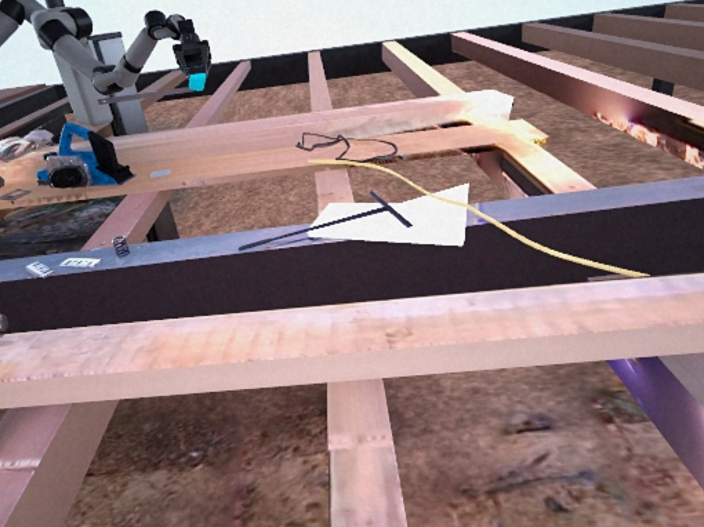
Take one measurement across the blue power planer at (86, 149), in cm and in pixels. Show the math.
Actual size ~ 15.7 cm
Edge pixels: (86, 128), (86, 187)
Size in pixels = 187 - 128 = 59 px
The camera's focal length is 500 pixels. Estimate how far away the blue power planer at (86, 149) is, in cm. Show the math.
Distance from the camera = focal length * actual size / size in pixels = 500 * 15.7 / 59 = 133.1 cm
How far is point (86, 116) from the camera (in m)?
1.909
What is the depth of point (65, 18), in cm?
164.9
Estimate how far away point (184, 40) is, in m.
1.436
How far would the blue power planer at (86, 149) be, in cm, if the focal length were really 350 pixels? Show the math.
Distance from the camera = focal length * actual size / size in pixels = 350 * 15.7 / 59 = 93.1 cm
